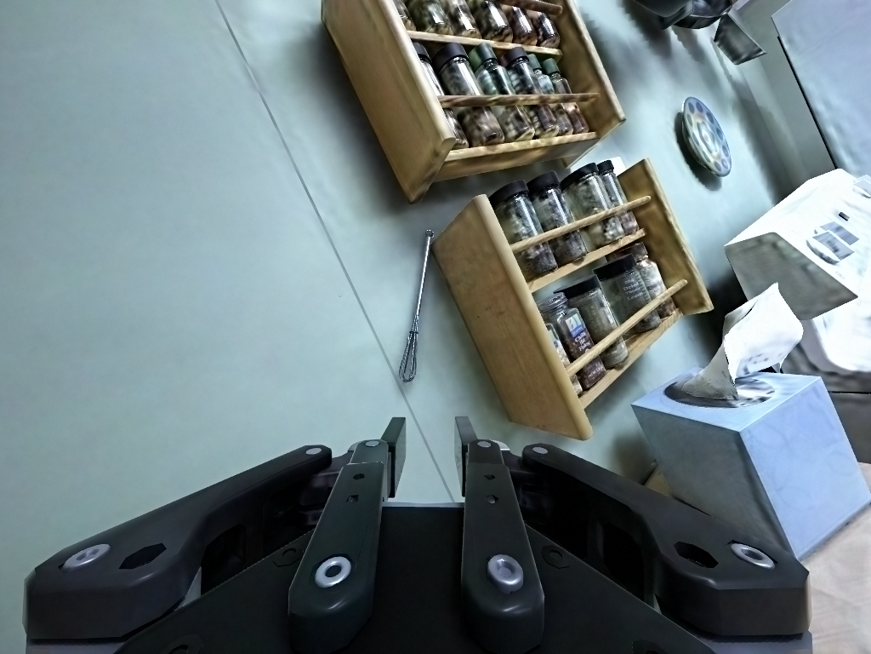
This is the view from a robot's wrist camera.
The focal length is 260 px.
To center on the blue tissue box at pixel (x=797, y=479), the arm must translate right.
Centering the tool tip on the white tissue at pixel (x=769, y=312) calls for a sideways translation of 0.366 m right.
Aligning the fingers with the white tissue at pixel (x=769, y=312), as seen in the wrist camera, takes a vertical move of 0.079 m up.
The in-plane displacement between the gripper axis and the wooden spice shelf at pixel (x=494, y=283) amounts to 0.057 m right and 0.101 m up.
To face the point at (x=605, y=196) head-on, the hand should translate 0.219 m right and 0.232 m up.
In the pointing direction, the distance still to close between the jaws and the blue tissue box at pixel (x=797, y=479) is 0.105 m.
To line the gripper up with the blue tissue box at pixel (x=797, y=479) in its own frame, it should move 0.336 m right and 0.078 m down.
